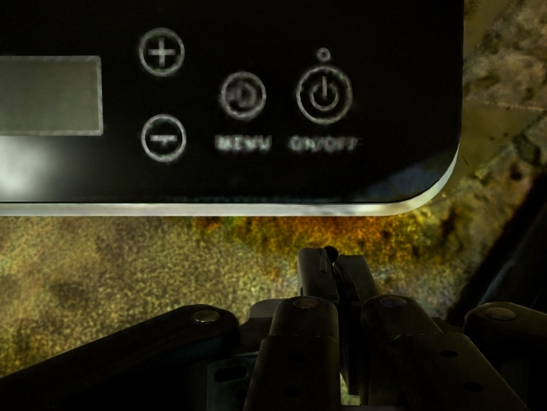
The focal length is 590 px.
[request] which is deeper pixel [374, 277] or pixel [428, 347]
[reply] Pixel [374, 277]
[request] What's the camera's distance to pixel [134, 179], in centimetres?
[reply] 17.7 centimetres
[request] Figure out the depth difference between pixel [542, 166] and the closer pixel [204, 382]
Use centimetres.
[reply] 11.6 centimetres
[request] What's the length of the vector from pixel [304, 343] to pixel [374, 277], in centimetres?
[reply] 12.9 centimetres
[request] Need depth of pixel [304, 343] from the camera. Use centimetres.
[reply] 8.6 centimetres
